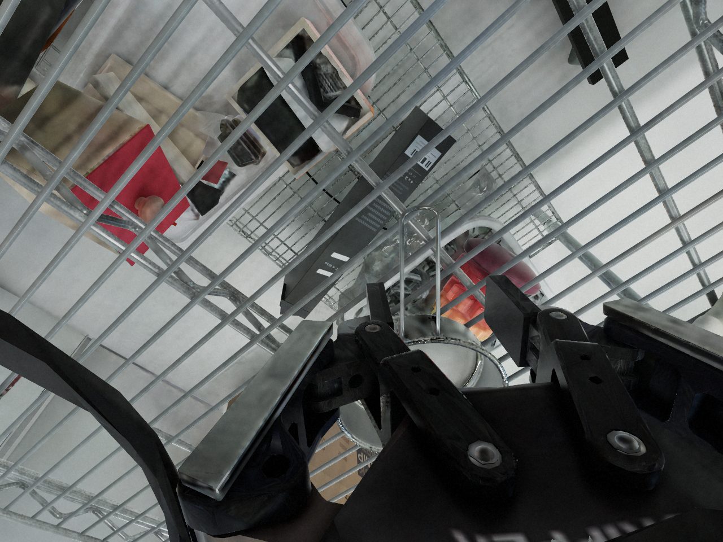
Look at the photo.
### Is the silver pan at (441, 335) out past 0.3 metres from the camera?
No

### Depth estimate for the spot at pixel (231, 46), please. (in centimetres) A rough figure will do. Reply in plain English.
The spot at pixel (231, 46) lies at roughly 15 centimetres from the camera.

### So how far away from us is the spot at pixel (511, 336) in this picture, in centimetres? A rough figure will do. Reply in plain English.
The spot at pixel (511, 336) appears at a camera distance of 14 centimetres.

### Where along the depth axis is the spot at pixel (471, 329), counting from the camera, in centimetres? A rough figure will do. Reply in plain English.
Relative to the camera, the spot at pixel (471, 329) sits at a depth of 70 centimetres.

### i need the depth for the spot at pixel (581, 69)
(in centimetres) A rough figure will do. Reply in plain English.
The spot at pixel (581, 69) lies at roughly 82 centimetres from the camera.

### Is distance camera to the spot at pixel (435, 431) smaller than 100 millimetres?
Yes

